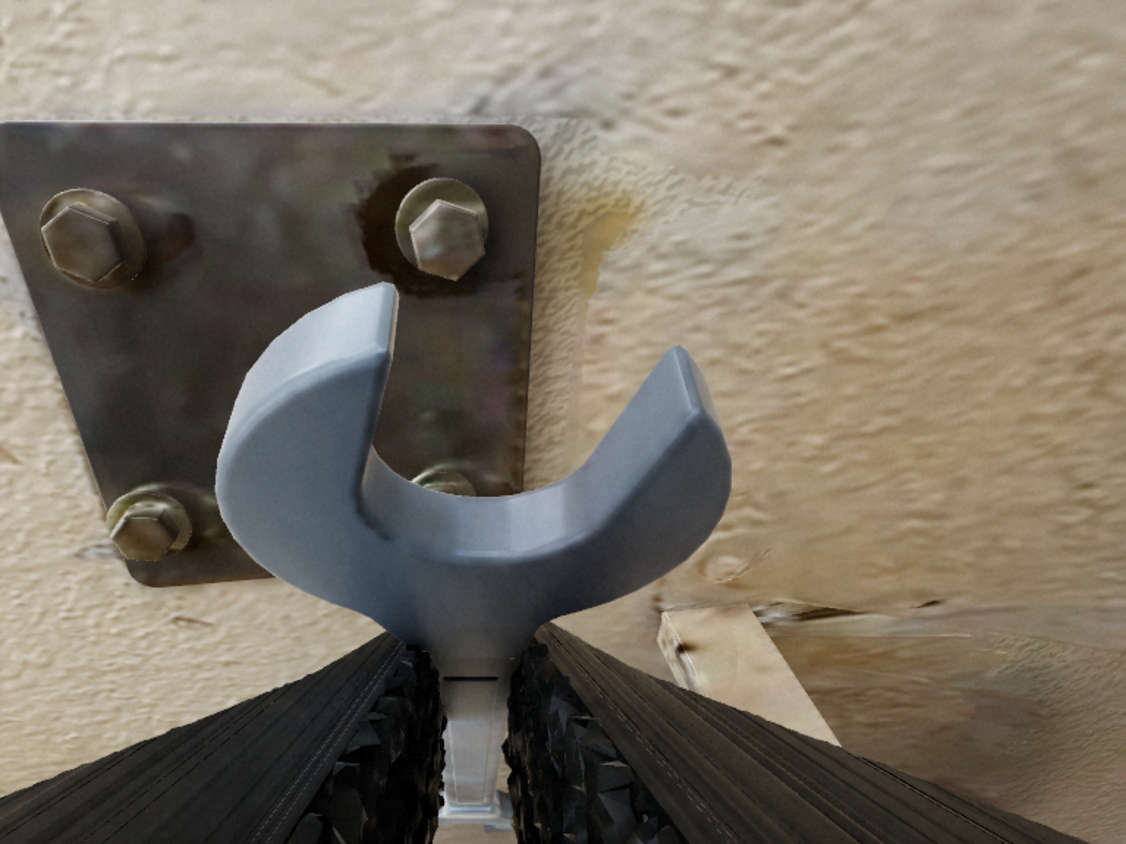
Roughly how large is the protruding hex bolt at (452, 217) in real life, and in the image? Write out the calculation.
True span ≈ 2.0 cm
Edges: (409, 261), (477, 193)
Apparent span = √((477 − 409)² + (261 − 193)²) = 96 px
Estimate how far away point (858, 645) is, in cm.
23.2
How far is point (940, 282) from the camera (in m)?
0.17
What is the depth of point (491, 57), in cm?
13.2
